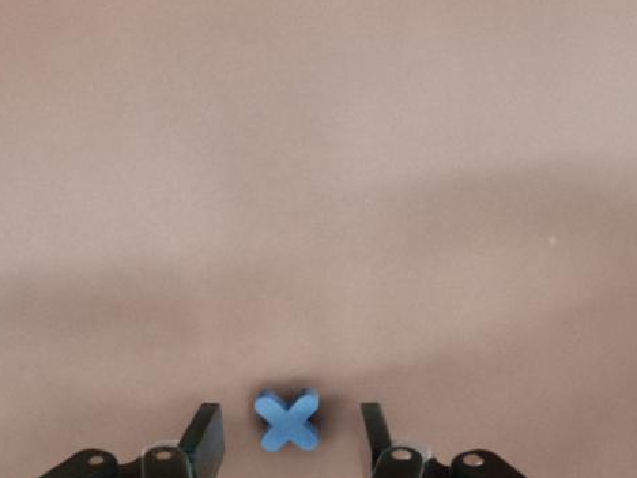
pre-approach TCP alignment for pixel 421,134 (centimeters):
4.8 right, 10.7 up
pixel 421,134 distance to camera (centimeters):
16.2
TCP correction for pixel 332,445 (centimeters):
1.5 right, 1.9 down
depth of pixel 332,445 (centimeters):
17.7
